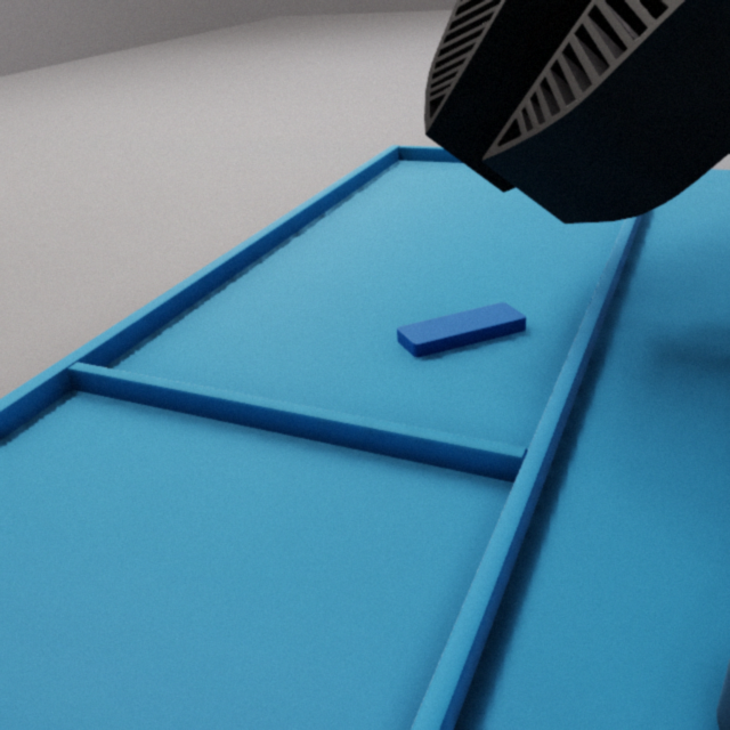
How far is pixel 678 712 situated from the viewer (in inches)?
3.05

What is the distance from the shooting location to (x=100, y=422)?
0.441 feet

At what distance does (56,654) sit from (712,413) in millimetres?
104

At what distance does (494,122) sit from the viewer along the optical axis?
146mm

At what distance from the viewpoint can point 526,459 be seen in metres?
0.109

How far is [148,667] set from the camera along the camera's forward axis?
8.7 centimetres

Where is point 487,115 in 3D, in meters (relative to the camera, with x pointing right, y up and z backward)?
(0.024, 0.049, -0.145)

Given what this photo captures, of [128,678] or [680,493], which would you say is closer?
[128,678]

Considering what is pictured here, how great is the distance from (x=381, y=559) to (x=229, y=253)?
11.2 centimetres

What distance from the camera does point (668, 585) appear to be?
92 mm

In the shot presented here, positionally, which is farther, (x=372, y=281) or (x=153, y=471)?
(x=372, y=281)

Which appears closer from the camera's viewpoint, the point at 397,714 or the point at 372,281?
the point at 397,714

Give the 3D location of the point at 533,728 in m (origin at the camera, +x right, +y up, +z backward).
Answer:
(0.017, -0.038, -0.077)

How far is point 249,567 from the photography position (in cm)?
10.0

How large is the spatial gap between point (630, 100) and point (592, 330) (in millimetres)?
45

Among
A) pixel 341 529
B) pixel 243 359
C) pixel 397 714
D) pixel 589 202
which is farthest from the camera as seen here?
pixel 243 359

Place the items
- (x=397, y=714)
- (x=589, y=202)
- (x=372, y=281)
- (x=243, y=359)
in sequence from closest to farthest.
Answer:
1. (x=397, y=714)
2. (x=589, y=202)
3. (x=243, y=359)
4. (x=372, y=281)

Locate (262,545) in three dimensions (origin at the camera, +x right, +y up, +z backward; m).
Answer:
(-0.014, -0.025, -0.104)

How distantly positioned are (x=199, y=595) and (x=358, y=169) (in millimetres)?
185

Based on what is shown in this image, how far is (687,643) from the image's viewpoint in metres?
0.085

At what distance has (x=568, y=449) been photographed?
0.386ft

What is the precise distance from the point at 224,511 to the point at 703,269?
12.6cm
